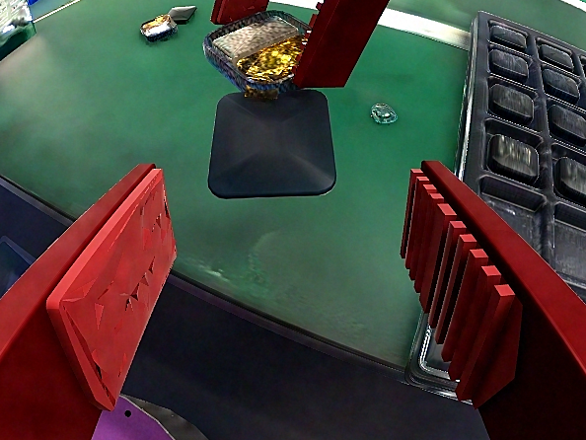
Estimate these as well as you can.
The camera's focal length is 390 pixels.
Tell me the distance between the camera and the dark grey rounded block located at x=522, y=110.
Answer: approx. 11.3 in
Tell me the distance between the camera and the spot at pixel x=564, y=43.
Answer: approx. 14.2 in
Tell me the distance between the camera and the spot at pixel x=284, y=256.
Answer: approx. 9.8 in
Tell me the distance between the camera and the spot at pixel x=261, y=297.
Answer: approx. 9.2 in
Tell me the distance between the camera and the spot at pixel x=149, y=257.
Answer: approx. 2.6 in
